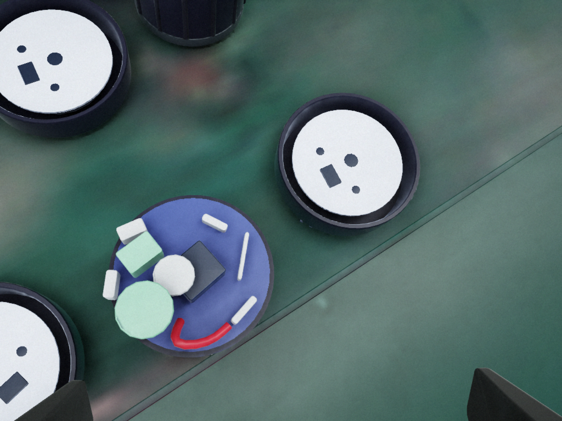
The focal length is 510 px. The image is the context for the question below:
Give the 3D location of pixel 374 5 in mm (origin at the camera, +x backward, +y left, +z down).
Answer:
(-281, -52, -114)

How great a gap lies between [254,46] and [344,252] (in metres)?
0.116

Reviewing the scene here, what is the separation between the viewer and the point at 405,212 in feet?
0.817

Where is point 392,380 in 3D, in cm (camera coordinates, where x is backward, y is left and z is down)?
(-22.5, -5.0, 7.6)

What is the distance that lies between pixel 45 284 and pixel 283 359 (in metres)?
0.107

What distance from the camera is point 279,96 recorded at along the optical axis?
0.843 ft

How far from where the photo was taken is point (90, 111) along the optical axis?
0.218m

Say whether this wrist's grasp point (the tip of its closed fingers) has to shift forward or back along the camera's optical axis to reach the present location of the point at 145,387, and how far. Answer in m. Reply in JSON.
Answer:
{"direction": "forward", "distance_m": 0.092}

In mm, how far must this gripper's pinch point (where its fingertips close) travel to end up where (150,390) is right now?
111

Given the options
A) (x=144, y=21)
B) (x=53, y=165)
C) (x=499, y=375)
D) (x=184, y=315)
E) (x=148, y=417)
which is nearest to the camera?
(x=499, y=375)

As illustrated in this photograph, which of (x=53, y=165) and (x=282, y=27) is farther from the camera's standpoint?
(x=282, y=27)

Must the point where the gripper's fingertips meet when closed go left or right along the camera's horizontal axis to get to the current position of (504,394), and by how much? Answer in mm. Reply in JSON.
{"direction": "right", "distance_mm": 44}

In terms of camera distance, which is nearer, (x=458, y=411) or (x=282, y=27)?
(x=458, y=411)

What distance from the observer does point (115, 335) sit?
0.214m

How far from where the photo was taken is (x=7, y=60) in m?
0.223

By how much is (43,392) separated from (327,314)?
119 mm

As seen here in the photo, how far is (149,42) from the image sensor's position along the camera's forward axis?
10.03 inches

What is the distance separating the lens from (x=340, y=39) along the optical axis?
10.70 inches

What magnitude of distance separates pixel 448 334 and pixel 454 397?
0.028 meters

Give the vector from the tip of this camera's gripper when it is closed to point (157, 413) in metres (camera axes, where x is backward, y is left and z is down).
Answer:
(-0.089, 0.050, 0.040)

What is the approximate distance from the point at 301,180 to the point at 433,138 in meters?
0.082

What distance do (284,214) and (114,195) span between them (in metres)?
0.079

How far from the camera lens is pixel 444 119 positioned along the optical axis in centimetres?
26.7

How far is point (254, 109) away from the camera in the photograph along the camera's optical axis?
0.253m

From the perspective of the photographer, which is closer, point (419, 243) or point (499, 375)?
point (499, 375)

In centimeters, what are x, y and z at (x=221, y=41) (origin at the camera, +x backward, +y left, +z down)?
(-26.1, 3.1, -8.7)

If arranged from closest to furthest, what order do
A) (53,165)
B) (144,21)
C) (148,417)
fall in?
(148,417)
(53,165)
(144,21)
